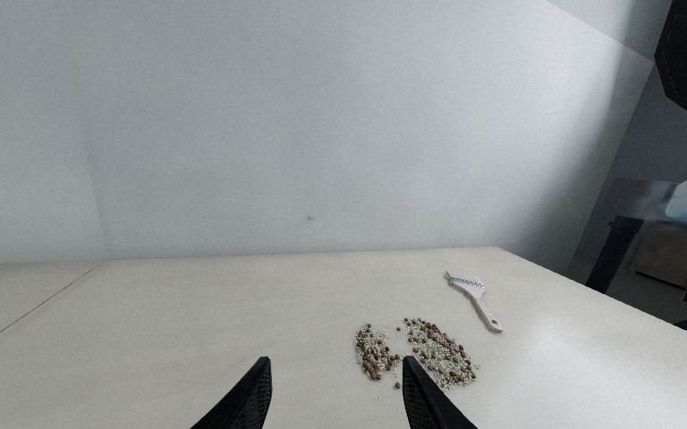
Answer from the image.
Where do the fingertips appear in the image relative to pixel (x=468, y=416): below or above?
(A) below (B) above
B
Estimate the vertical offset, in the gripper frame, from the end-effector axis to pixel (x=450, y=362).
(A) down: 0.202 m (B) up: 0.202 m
A
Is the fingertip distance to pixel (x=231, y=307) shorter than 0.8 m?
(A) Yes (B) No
A
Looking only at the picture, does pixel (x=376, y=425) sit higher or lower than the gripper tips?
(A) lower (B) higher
A
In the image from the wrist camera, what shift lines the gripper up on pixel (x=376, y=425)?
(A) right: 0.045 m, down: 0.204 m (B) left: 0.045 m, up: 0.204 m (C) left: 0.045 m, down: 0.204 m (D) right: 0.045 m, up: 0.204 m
A
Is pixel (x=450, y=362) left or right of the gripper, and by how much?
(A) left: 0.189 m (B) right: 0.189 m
B
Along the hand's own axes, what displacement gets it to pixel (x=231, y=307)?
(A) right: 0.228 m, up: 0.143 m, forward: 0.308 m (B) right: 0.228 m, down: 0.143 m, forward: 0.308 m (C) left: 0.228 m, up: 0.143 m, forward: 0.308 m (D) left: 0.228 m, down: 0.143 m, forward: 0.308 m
D
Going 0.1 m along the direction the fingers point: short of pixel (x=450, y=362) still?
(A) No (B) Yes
B
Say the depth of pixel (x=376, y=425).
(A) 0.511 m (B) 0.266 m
B
